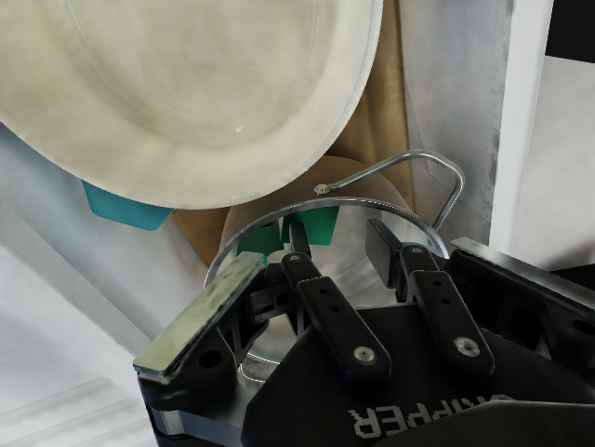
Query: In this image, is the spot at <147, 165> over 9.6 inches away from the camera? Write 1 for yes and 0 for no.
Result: 0
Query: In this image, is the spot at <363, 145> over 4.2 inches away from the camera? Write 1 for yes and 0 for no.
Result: 1
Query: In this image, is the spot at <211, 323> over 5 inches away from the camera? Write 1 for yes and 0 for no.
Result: 0
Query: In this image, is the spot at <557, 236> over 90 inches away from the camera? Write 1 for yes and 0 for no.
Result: 0
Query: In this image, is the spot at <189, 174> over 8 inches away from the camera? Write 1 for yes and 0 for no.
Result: 0
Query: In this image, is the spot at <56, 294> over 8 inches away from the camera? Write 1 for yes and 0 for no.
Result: 0
